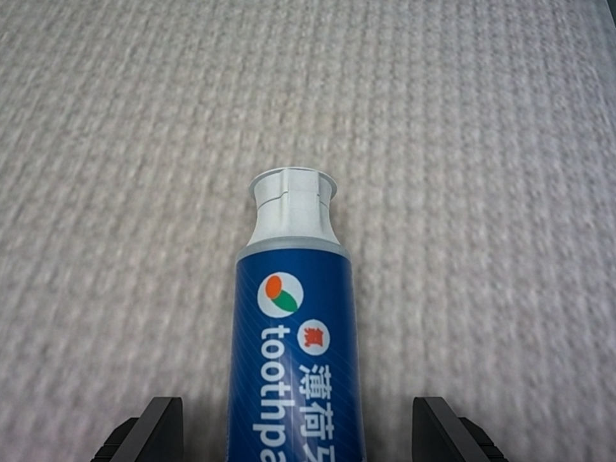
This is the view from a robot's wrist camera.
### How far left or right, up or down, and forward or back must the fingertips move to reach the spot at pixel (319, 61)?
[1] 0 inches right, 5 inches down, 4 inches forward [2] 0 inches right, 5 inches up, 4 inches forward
2

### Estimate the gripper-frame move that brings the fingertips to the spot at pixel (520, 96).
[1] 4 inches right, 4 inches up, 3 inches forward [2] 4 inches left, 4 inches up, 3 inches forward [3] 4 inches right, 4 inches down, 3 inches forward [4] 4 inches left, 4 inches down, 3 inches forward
1

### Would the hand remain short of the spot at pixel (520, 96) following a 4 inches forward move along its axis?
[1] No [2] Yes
1

